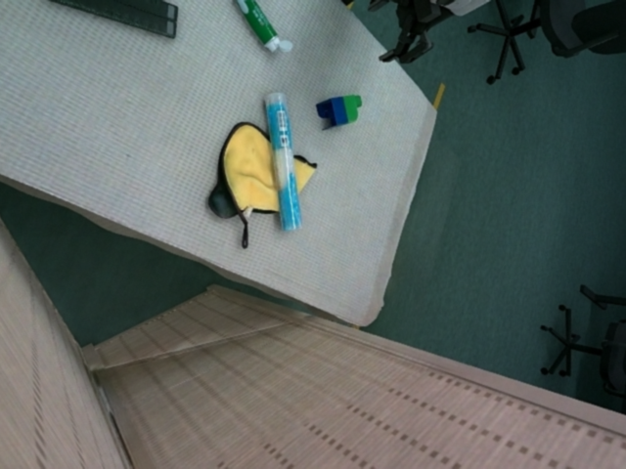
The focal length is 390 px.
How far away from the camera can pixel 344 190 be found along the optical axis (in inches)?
40.49

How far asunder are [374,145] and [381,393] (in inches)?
26.41

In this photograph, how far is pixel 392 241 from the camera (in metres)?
1.139

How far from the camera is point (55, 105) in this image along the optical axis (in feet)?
2.158

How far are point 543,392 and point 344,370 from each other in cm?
33.7

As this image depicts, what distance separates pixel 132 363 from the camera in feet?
3.562

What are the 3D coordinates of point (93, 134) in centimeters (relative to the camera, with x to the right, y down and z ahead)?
(-38.4, -17.6, 69.1)

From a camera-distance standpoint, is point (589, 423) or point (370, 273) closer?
point (589, 423)

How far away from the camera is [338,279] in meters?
1.023

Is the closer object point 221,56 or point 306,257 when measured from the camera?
point 221,56

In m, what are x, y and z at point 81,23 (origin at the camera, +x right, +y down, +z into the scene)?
(-0.397, -0.362, 0.678)

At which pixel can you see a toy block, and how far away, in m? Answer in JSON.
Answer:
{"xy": [324, 111], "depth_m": 0.983}

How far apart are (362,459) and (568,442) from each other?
259 millimetres

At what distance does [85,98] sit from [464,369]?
795mm

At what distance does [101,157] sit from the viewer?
69.9 centimetres

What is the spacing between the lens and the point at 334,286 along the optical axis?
3.327 feet

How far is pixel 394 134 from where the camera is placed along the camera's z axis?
1.134 meters
